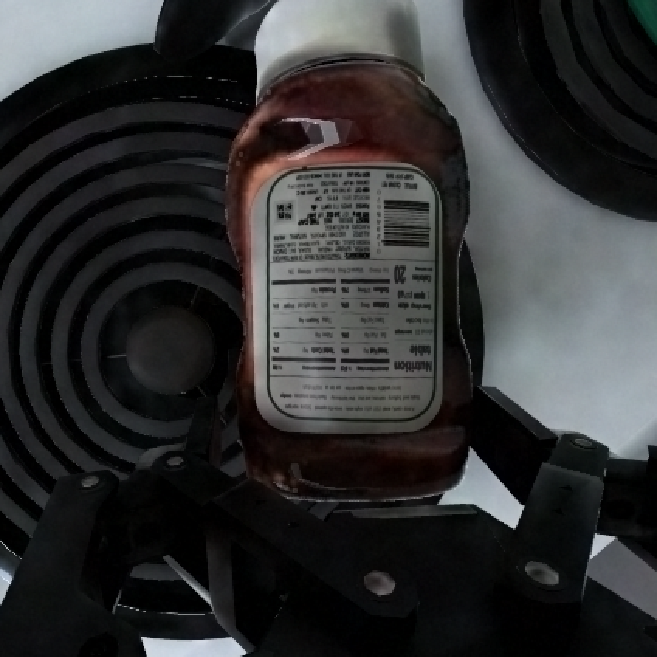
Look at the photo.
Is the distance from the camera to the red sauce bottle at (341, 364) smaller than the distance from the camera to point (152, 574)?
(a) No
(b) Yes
(b) Yes
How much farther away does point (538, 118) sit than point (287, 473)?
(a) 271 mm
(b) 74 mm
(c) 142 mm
(b) 74 mm
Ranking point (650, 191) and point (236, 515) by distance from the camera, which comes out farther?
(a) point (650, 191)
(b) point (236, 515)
(a) point (650, 191)
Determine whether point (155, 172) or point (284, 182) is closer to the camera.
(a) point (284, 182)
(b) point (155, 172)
(a) point (284, 182)
